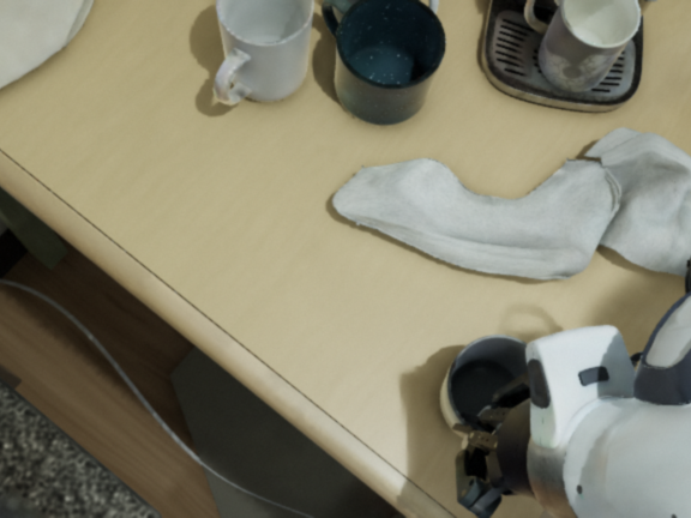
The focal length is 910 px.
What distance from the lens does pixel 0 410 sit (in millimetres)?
1123

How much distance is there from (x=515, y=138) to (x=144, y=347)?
919 mm

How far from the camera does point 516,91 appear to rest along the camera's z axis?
0.95 m

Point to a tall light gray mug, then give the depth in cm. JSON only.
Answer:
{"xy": [258, 47], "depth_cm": 82.6}

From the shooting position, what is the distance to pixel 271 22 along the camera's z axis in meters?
0.94

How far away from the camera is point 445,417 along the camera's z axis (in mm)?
839

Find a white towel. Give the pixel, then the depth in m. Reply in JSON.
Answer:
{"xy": [654, 222], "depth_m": 0.870}

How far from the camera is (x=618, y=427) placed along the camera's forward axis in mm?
530

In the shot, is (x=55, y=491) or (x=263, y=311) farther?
(x=55, y=491)

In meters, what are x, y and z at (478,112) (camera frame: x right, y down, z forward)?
(0.140, -0.155, 0.957)

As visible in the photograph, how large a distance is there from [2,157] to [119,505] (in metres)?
0.45

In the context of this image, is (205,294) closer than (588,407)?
No

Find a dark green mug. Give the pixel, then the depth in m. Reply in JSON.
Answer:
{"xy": [378, 49], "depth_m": 0.965}

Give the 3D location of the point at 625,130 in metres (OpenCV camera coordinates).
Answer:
(0.277, -0.127, 0.897)

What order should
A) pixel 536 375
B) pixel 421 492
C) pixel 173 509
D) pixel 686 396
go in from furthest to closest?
pixel 173 509 → pixel 421 492 → pixel 536 375 → pixel 686 396

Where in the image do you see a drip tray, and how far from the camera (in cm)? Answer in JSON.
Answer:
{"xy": [533, 43], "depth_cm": 96.3}

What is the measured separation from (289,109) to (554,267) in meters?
0.32

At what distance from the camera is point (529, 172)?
94.0 centimetres

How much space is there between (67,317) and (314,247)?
885 millimetres

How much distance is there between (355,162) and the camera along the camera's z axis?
0.93 m

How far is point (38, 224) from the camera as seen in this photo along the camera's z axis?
1.51 m
